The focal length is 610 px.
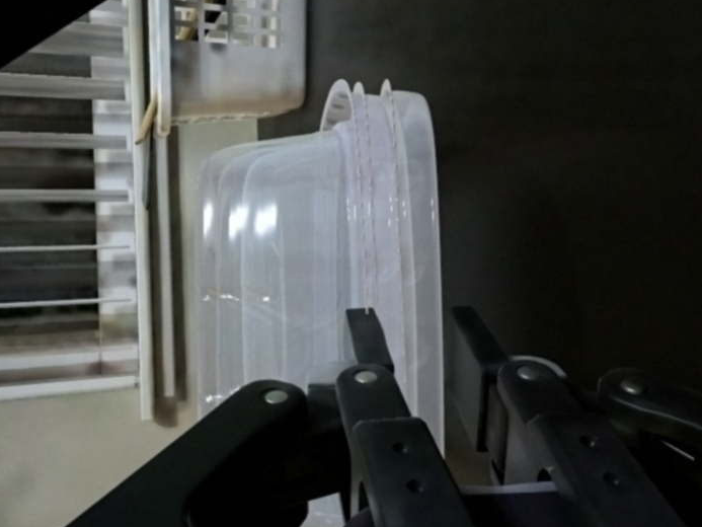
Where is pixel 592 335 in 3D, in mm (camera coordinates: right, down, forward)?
(76, 23, 196)

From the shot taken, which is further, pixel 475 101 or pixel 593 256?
pixel 475 101

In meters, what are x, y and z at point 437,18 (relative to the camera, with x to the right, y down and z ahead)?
(0.040, -0.114, 0.285)

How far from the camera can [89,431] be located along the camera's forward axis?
0.898 m

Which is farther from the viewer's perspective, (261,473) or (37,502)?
(37,502)

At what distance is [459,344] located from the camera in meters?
0.153

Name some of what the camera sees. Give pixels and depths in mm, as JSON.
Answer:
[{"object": "white basket", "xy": [230, 76], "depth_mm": 468}]

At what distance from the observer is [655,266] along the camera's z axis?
6.74 inches

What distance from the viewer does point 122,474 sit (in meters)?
0.915

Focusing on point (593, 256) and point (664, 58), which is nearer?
point (664, 58)

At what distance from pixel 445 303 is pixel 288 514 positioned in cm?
18.1

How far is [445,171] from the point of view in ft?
0.928

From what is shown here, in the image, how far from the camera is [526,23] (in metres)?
0.222

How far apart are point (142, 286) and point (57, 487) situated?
31.7 centimetres

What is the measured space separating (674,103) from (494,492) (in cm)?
12.1

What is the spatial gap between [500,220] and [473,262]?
27 millimetres

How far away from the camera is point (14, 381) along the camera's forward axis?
3.178 feet

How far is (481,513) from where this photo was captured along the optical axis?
0.090 m
